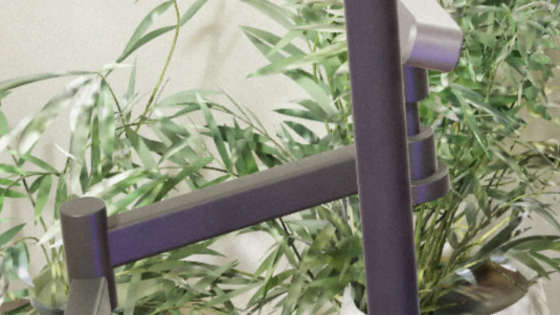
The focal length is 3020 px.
Prompt: In the actual world, the small potted plant near <90, 104> is how far from the green plant near <473, 311> in m?
Response: 0.35

Prompt: I'd like the distance from the camera to the green plant near <473, 311>. In m, please.
Response: 2.39

Prompt: Estimate depth: the small potted plant near <90, 104>. In m, please.
Response: 2.43

Prompt: Distance from pixel <242, 140> to pixel <17, 256> in m?
Response: 0.34

